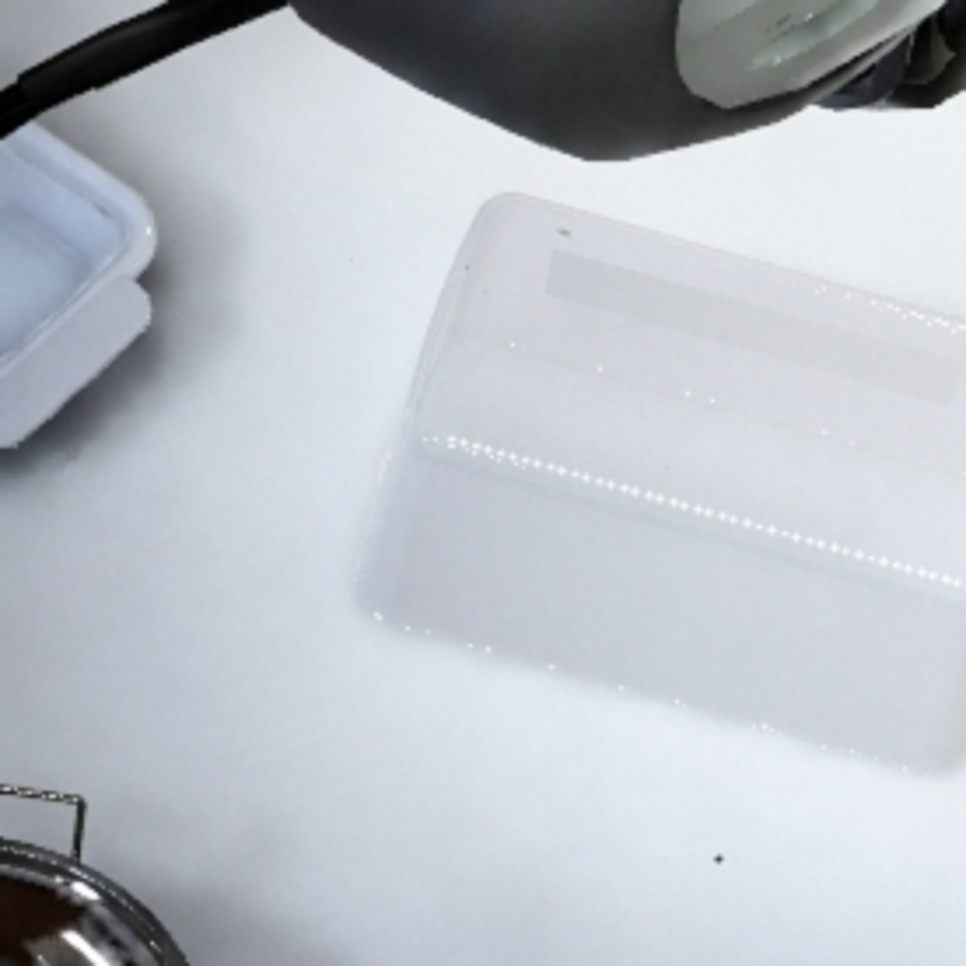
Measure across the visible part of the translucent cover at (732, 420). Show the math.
Actual size: about 10.0 cm
Edges: (655, 699), (776, 266)
Size in pixels = sqrt((776 - 655)^2 + (699 - 266)^2) = 450 px
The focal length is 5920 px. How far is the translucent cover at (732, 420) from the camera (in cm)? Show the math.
Depth = focal length * actual size / size in pixels = 5920 * 10.0 / 450 = 131.6 cm
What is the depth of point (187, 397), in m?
1.346
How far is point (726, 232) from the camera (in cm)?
140.5
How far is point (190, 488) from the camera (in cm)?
133.2
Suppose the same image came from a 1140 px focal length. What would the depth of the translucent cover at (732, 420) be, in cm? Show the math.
Depth = focal length * actual size / size in pixels = 1140 * 10.0 / 450 = 25.3 cm
